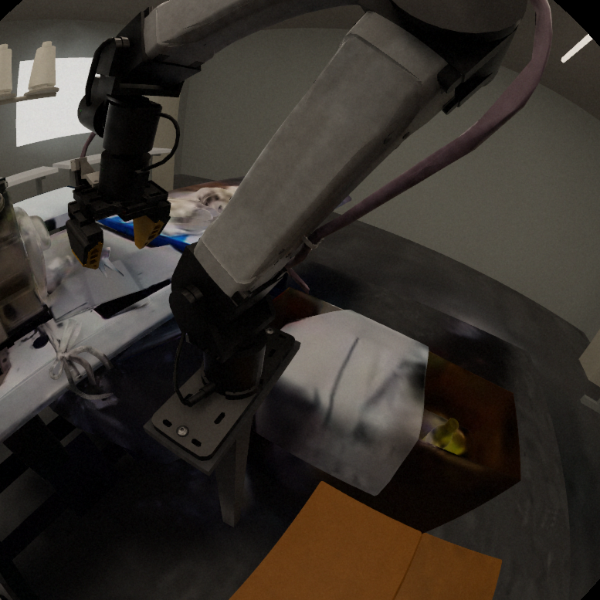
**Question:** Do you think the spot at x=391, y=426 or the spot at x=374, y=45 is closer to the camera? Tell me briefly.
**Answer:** The spot at x=374, y=45 is in front.

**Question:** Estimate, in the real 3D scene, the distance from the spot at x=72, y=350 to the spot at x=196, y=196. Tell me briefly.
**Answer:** Somewhere around 74 centimetres.

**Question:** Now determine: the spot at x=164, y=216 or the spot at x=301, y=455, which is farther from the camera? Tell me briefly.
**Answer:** The spot at x=301, y=455 is further away.

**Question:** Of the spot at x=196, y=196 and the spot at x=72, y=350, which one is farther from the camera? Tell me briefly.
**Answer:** The spot at x=196, y=196 is the more distant one.

